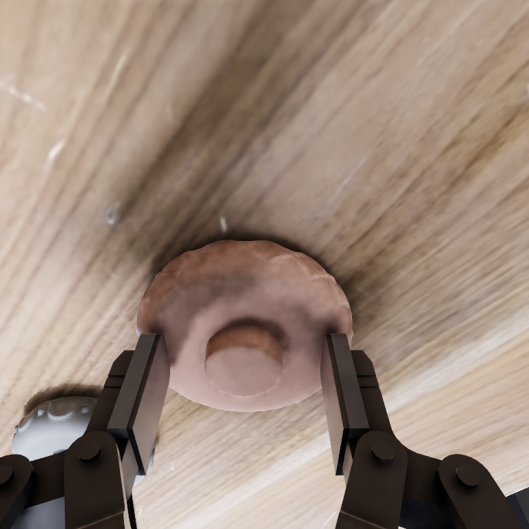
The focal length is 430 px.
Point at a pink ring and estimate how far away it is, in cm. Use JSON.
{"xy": [244, 295], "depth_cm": 13.3}
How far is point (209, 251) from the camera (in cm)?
13.4
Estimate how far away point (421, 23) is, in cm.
10.6
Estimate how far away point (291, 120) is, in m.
0.119
